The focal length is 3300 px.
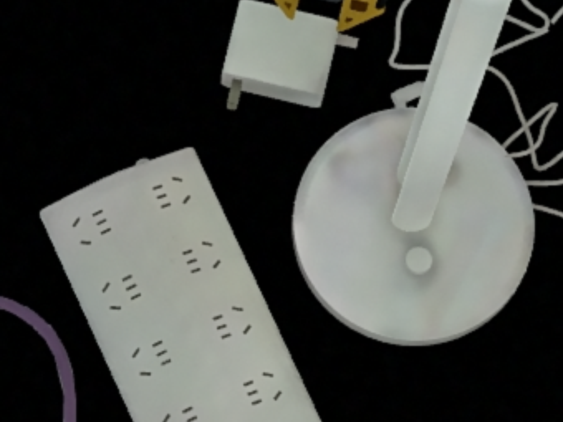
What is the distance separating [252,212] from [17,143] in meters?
0.154

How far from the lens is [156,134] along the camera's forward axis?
2086 millimetres

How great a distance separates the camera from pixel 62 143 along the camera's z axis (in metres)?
2.081

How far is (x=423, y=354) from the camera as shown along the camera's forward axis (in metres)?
2.057

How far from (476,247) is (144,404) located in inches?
9.12

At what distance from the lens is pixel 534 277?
2074mm

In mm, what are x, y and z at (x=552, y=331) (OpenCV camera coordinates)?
(170, 76, 2065)

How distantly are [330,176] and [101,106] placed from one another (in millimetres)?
152

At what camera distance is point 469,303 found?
2050 millimetres

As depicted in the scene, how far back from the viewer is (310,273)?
205.0 cm

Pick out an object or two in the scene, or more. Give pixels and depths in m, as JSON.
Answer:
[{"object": "white power strip", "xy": [222, 350], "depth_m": 2.012}, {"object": "white plug adapter", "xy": [267, 33], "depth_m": 2.076}, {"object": "white desk lamp", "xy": [452, 255], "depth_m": 2.058}]

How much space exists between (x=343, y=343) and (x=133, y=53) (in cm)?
23.0

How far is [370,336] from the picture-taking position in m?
2.054

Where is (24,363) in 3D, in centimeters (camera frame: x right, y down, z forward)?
(-15.9, 9.4, 204.2)

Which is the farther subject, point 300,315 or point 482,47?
point 300,315

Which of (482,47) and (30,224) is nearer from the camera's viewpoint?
(482,47)

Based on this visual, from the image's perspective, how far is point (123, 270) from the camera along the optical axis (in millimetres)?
2024
